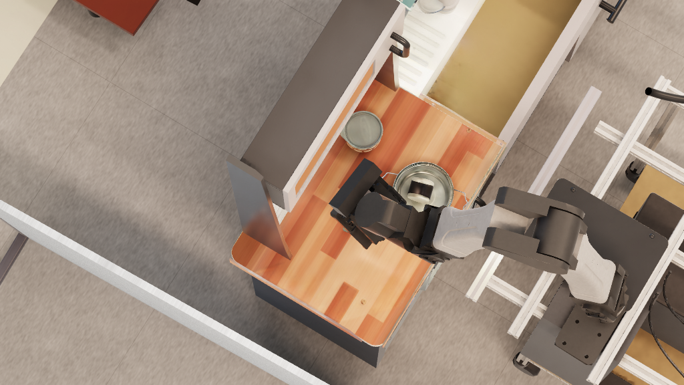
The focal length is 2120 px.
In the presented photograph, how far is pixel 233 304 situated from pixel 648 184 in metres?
0.79

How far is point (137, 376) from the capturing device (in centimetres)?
390.4

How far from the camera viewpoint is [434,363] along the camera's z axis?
390.9 centimetres

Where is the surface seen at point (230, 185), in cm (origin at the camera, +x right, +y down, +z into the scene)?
(-21.0, -1.3, 398.0)

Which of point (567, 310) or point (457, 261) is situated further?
point (457, 261)

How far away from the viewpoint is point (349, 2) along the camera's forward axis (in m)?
3.00

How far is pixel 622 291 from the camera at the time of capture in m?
3.25

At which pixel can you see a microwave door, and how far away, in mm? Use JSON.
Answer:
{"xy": [313, 154], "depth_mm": 2962}

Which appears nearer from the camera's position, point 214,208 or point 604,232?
point 604,232

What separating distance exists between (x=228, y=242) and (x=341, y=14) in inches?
41.04

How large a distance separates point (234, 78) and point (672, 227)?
95.0 centimetres

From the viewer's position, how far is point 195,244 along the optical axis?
3956mm

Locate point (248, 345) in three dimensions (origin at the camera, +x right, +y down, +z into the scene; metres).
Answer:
(-0.140, 0.228, 3.165)

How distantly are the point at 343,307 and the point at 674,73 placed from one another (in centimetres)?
97.8

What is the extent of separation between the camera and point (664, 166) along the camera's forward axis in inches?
133.47

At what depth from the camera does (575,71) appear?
4.03 meters

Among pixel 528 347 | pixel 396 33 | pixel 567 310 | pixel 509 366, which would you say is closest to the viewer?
pixel 396 33

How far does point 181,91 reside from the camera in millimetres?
4018
